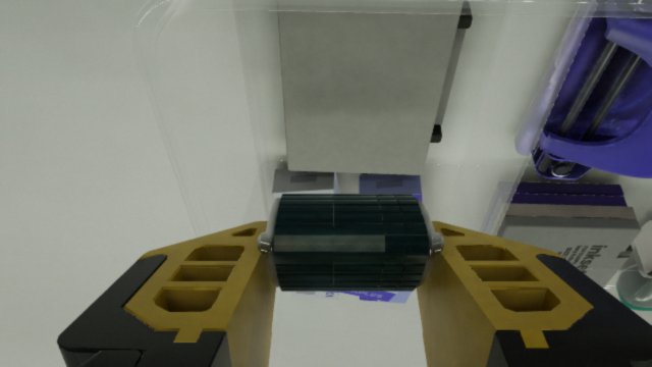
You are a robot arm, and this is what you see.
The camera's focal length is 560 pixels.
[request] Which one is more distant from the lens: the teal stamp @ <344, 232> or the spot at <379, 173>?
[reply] spot at <379, 173>
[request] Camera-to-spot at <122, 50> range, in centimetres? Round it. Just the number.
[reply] 21
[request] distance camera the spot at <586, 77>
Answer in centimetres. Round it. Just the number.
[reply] 20
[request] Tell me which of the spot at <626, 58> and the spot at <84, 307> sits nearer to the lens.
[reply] spot at <626, 58>
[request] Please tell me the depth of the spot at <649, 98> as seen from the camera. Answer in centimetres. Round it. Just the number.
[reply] 21
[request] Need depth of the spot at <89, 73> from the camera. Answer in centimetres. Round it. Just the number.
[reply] 22
